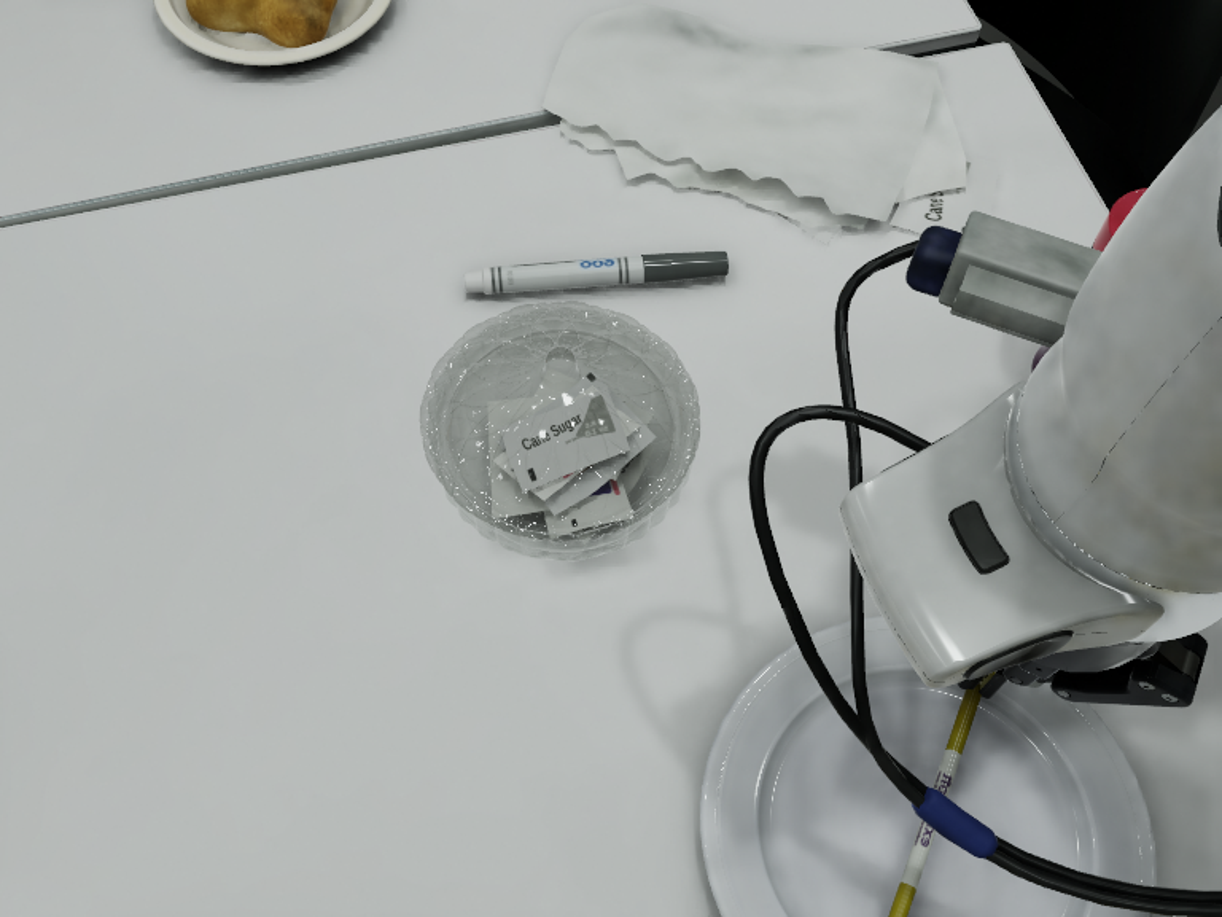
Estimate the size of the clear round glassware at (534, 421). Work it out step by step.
Actual size ≈ 12.5 cm
Opposite edges: (420, 421), (699, 421)
Apparent size = 699 - 420 = 279 px
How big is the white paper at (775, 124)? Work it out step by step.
Actual size ≈ 24.5 cm
Opposite edges: (550, 80), (965, 162)
Apparent size = √((965 - 550)² + (162 - 80)²) = 423 px
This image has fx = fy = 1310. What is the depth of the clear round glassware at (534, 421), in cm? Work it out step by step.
Distance = focal length × actual size / apparent size = 1310 × 12.5 / 279 = 58.7 cm
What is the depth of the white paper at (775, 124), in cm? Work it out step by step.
Distance = focal length × actual size / apparent size = 1310 × 24.5 / 423 = 75.9 cm
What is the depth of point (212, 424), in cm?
65.3
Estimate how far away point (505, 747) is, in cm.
57.4
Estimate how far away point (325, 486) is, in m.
0.637
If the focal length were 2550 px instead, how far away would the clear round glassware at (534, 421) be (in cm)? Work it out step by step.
Distance = focal length × actual size / apparent size = 2550 × 12.5 / 279 = 114.2 cm
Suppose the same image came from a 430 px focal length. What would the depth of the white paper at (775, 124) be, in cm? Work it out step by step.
Distance = focal length × actual size / apparent size = 430 × 24.5 / 423 = 24.9 cm
